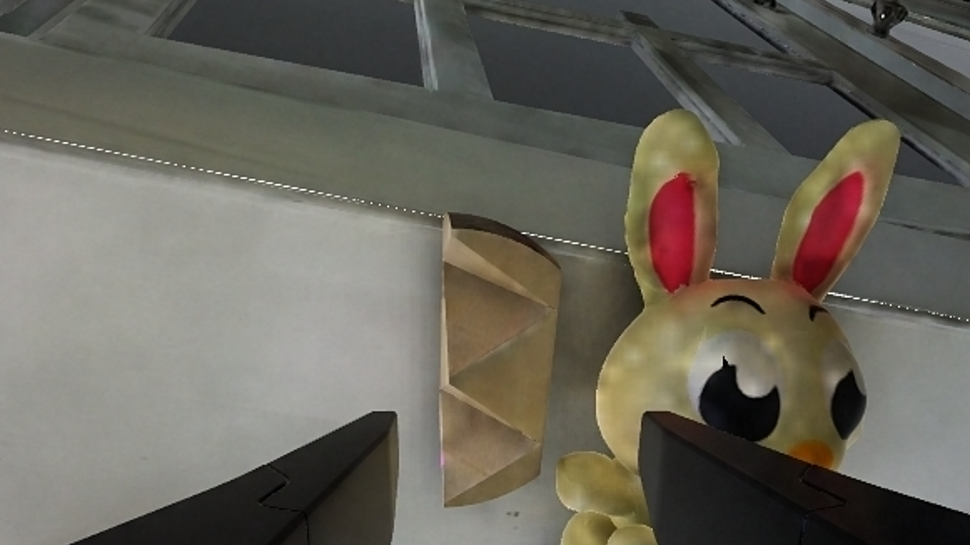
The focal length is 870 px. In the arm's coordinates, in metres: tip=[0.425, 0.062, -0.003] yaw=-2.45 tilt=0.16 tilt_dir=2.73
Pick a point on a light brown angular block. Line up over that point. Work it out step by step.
Light brown angular block: pixel (508, 385)
Where the gripper would land: (488, 273)
Gap right in the image ≈ 0.004 m
Gap up in the image ≈ -0.024 m
Image right, in the arm's axes = (cos(yaw), sin(yaw)) = (cos(-2.45), sin(-2.45)) = (-0.770, -0.638)
Image up, in the arm's axes = (-sin(yaw), cos(yaw)) = (0.638, -0.770)
Move = gap right × image right + gap up × image up = 0.004 × (-0.770, -0.638) + (-0.024) × (0.638, -0.770) = (-0.018, 0.016) m
New position = tip + move = (0.425, 0.062) + (-0.018, 0.016) = (0.407, 0.078) m
Length of the move = √((-0.018)² + 0.016²) = 0.024 m
Lined up already (within 0.02 m)? 0.024 ≥ 0.02, so no
